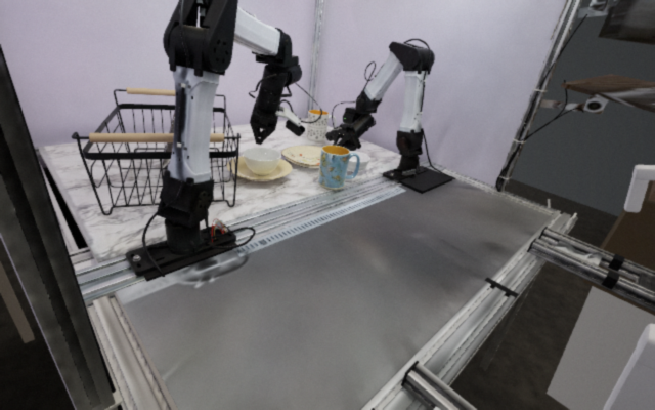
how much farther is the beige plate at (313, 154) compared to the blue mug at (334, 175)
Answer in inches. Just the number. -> 10.3
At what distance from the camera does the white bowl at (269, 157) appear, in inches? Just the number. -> 41.2
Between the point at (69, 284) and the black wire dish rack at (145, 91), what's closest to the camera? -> point at (69, 284)
